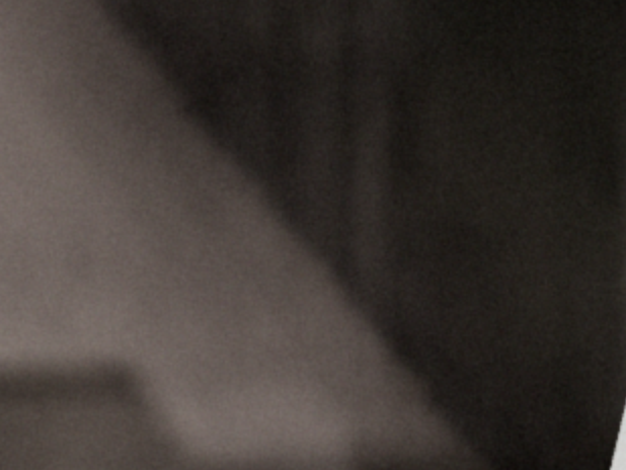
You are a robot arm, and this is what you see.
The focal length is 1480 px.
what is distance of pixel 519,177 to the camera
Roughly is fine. Roughly 11cm
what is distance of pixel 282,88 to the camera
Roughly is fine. Roughly 10cm
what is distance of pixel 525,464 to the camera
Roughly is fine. Roughly 13cm
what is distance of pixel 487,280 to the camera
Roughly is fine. Roughly 12cm
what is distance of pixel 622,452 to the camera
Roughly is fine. Roughly 28cm
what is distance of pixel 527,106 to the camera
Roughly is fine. Roughly 11cm
